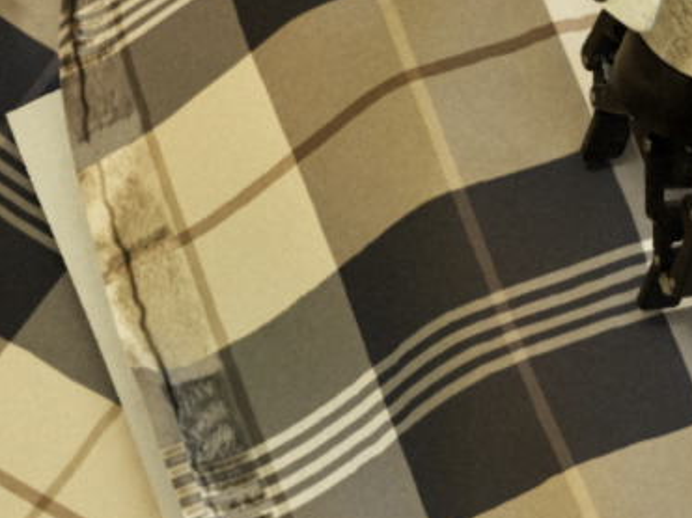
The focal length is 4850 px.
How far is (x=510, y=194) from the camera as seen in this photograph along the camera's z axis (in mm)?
2409

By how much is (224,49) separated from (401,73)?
11.8 centimetres

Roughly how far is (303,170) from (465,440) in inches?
7.61

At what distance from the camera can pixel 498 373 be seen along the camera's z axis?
2364 mm

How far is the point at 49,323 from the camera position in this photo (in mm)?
2672

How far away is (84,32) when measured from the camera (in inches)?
102.42

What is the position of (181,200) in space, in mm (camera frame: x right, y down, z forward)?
(-85, -30, 2516)

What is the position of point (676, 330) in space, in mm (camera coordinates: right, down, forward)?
(162, 35, 2372)

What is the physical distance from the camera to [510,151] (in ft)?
7.952

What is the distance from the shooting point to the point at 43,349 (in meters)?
2.664

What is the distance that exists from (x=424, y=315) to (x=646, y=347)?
0.112m

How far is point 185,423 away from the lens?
8.018 ft

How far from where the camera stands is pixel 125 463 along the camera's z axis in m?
2.624

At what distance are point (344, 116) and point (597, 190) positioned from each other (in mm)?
145

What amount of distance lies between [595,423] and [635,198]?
0.125 meters

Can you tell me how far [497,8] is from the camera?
2482 millimetres

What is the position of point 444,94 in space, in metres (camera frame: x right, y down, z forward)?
(0.050, -0.083, 2.446)
